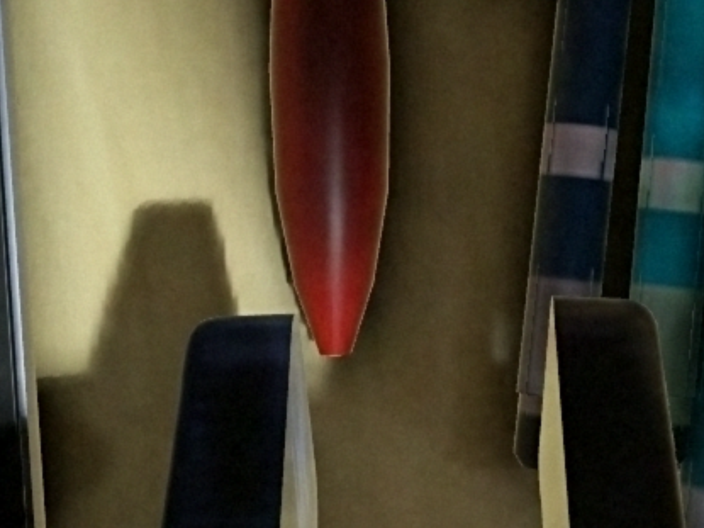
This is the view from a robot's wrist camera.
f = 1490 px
The vector from the light blue white pencil located at (689,206) to the red pen located at (352,53) has a length of 35 mm.
Looking through the camera, the red pen located at (352,53) is about 138 mm away.
As for the point at (596,299) and the dark blue white pencil located at (565,175), the farther away is the dark blue white pencil located at (565,175).
The range from the camera to the point at (175,381) is 149 mm.
The light blue white pencil located at (689,206) lies at roughly 140 mm from the camera.
The range from the camera to the point at (138,231) is 149 mm.
